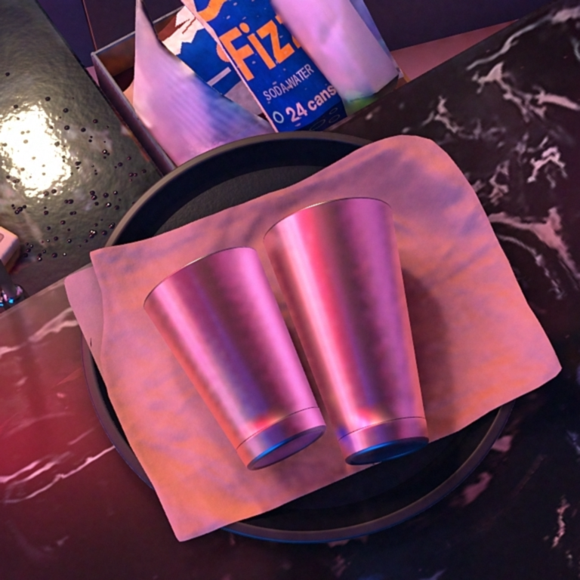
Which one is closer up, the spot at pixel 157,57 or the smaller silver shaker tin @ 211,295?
The smaller silver shaker tin @ 211,295
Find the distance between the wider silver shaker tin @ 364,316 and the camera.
76.5 centimeters
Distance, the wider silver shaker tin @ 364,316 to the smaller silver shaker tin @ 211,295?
10.2 centimeters
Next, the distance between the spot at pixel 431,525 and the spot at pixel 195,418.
18.0 centimeters
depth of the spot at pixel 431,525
79.3 centimeters
